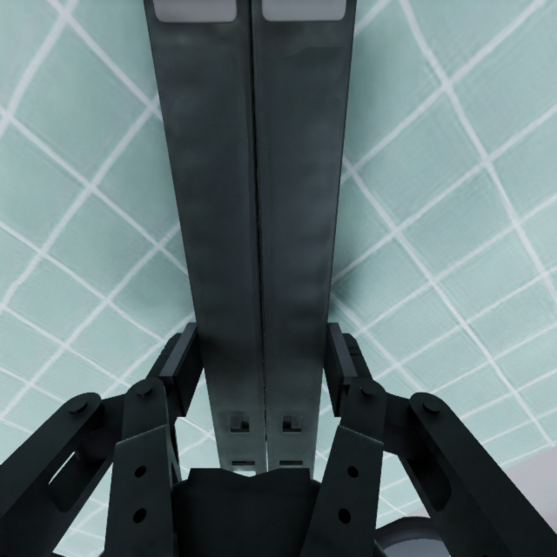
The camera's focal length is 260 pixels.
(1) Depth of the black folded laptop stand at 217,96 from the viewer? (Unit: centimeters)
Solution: The depth is 8.0 cm.
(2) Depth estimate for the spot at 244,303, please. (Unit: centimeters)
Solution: I'd estimate 11.2 cm.
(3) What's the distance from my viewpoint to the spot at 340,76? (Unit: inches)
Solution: 3.1 in from the camera.
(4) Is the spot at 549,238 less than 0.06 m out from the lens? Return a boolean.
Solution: false
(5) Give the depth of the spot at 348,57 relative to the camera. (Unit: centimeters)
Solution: Close to 7.6 cm.
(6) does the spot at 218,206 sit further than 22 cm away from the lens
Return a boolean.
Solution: false
